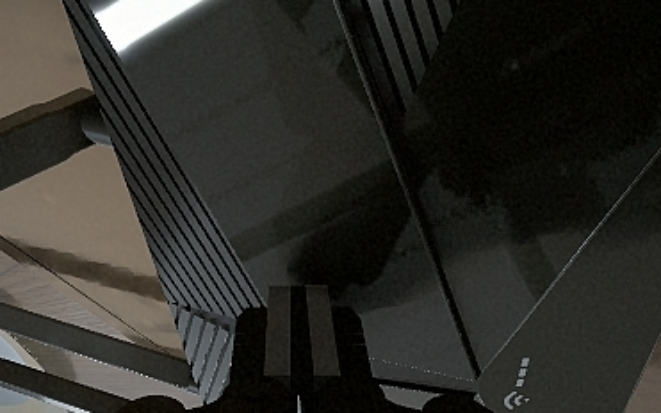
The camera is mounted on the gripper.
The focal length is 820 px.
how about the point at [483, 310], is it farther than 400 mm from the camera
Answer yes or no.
no

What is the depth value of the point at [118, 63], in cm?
16.3 cm

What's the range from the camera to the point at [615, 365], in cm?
20.4 cm

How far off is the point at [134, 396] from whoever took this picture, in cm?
53.3 cm

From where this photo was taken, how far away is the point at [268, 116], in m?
0.159 m

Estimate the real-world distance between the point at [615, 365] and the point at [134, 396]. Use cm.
39.5 cm

